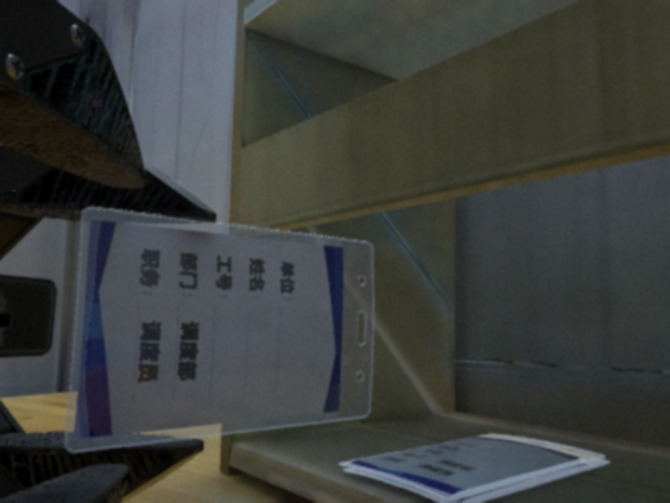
**Can you tell how far the id card located at x=296, y=359 is from the camera?**
22.5 cm

**Can you tell whether the id card located at x=296, y=359 is broader than 3 cm? Answer yes or no.**
yes

